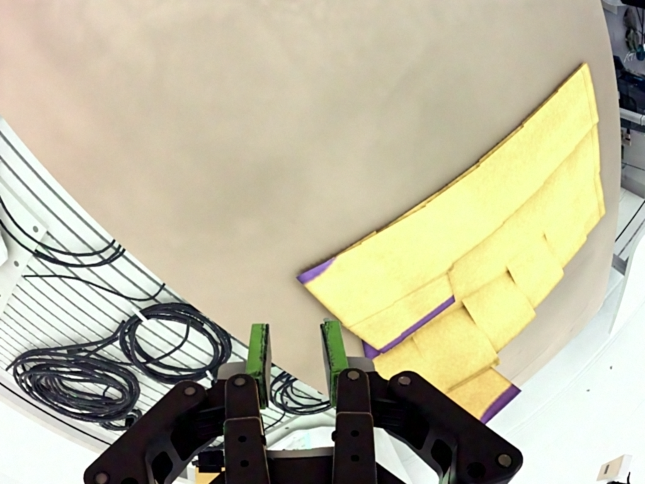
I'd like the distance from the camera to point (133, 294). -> 39 cm.
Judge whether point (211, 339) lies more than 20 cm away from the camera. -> Yes.
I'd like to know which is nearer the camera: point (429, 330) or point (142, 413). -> Point (429, 330).
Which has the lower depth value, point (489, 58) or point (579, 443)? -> Point (489, 58).
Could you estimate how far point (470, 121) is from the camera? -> 25 cm.
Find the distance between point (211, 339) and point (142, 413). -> 29 cm.
